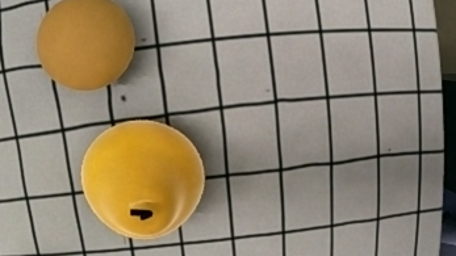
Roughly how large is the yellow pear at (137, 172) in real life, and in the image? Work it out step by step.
Physical size ≈ 7.3 cm
Edge pixels: (100, 135), (185, 220)
Size in the image = √((185 - 100)² + (220 - 135)²) = 120 px
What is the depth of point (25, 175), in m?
0.300
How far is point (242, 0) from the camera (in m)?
0.264
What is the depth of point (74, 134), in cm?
29.1
